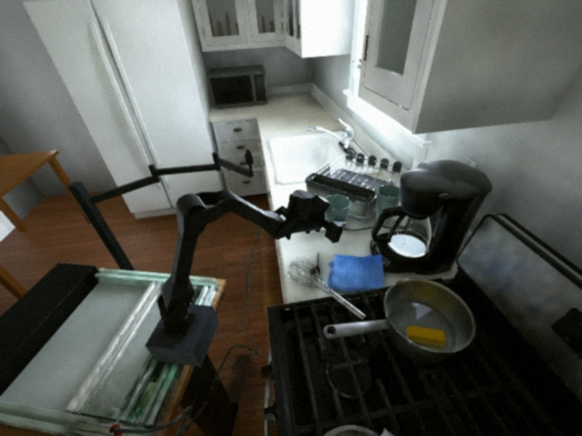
[request] For this photo, is the point at (341, 65) or the point at (3, 344) closer to the camera?
[reply] The point at (3, 344).
[request] Which is more close to camera, the grate near (285, 400) or the glass coffee carafe near (406, 239)?
[reply] The grate.
[request] What depth does the camera see the steel pot near (442, 311) at? A rough figure will do.
[reply] Approx. 69 centimetres.
[request] Which lies at the greater depth: the coffee maker near (436, 187) or the blue cloth near (361, 277)?
[reply] The blue cloth.
